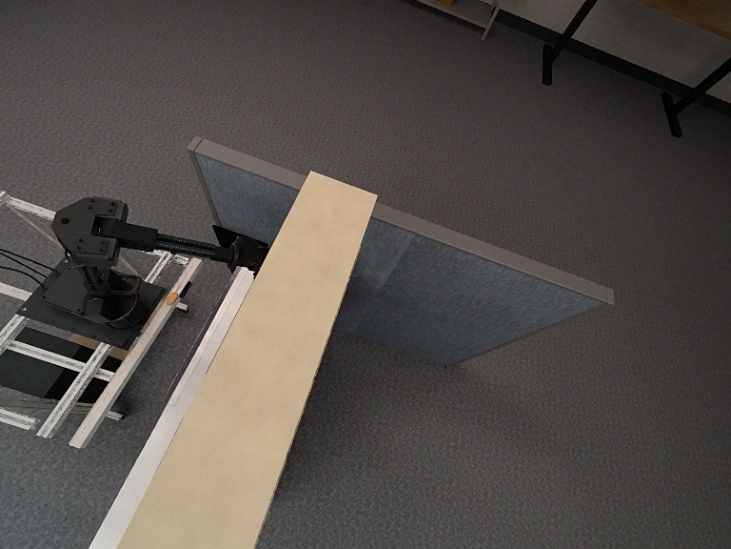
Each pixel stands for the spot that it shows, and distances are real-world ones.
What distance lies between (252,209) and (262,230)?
0.297 ft

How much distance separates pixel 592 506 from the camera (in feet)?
4.55

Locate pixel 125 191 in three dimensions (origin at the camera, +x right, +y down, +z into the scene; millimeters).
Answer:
(-1203, -417, 1581)

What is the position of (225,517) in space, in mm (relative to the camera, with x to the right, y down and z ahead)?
(-133, 229, 299)

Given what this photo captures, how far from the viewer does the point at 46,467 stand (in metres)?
1.09

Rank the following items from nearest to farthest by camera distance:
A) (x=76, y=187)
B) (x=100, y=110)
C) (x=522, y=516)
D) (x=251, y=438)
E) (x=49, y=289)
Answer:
1. (x=251, y=438)
2. (x=49, y=289)
3. (x=522, y=516)
4. (x=76, y=187)
5. (x=100, y=110)

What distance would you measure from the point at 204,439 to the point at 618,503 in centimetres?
189.9

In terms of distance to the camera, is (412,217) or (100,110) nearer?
(412,217)

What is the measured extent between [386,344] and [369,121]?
1527mm

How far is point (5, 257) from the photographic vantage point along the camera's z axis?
4.402 feet

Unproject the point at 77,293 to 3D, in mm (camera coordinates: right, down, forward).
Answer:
(-643, 41, 705)

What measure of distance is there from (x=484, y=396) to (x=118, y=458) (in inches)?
59.02

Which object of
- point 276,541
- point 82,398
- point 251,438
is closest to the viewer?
point 251,438

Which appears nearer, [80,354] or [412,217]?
[412,217]

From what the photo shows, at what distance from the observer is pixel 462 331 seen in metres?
1.12

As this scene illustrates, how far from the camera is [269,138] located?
1.92m

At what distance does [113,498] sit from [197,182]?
139.7 cm

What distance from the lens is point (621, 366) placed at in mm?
1724

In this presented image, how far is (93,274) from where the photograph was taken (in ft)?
1.83

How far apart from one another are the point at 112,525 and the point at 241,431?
533mm

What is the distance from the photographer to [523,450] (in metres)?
1.43

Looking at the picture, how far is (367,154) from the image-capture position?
2.02 m

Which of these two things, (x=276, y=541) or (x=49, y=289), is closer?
(x=49, y=289)
